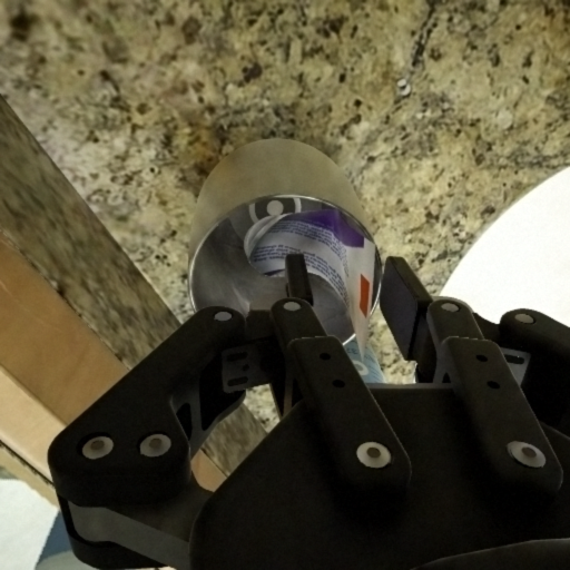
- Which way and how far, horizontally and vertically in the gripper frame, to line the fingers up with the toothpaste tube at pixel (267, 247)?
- The gripper should go 1.1 inches to the left and 0.5 inches down.
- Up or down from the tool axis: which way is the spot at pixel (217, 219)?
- In the gripper's own frame, the vertical direction toward the spot at pixel (217, 219) is up.
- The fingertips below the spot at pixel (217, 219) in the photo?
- Yes.
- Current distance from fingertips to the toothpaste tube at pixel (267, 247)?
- 2.6 inches away.
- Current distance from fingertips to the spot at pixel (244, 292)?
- 3.5 inches away.
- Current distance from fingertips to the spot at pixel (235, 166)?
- 2.9 inches away.
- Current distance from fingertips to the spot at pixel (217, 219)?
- 2.0 inches away.
